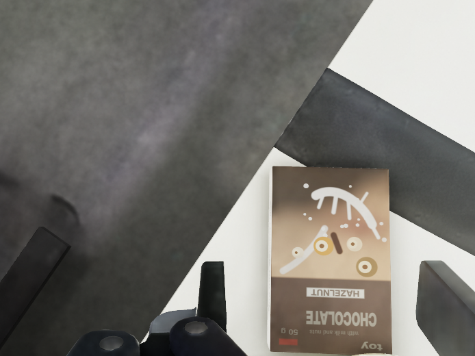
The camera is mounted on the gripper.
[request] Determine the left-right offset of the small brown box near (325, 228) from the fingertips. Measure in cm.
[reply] Right 1.3 centimetres
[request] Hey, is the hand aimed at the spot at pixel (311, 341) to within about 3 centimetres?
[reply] No
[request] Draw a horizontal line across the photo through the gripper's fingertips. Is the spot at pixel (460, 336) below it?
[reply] Yes
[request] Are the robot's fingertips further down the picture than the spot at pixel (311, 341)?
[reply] No
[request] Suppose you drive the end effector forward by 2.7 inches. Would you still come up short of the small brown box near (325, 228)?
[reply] No
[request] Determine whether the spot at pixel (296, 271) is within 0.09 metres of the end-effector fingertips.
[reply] Yes
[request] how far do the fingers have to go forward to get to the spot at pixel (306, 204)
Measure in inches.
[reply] 2.2 inches
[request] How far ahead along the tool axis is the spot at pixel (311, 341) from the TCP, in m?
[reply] 0.035 metres
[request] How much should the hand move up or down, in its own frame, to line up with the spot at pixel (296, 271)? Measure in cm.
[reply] Down 1.7 centimetres
